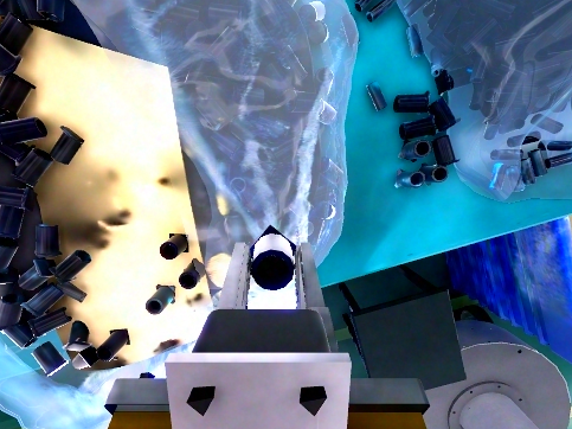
(1) I'm trying to tell which is farther from the camera, point column 529, row 327 or the black hollow cylinder at column 275, row 274.
a. the black hollow cylinder at column 275, row 274
b. point column 529, row 327
Solution: b.
(2) How far back from the lens is point column 565, row 306?
a. 5.2 in
b. 8.9 in
c. 26.1 in
d. 15.3 in
Solution: c.
(3) Depth estimate for the stool at column 400, row 340, please.
a. 17.8 in
b. 29.1 in
c. 47.6 in
Solution: b.
(4) I'd like the distance from the camera to point column 96, row 166.
a. 11.8 in
b. 6.3 in
Solution: a.
(5) Give the 3D distance separating the stool at column 400, row 340 and the black hollow cylinder at column 275, row 274.
a. 17.9 in
b. 11.0 in
c. 29.1 in
Solution: c.
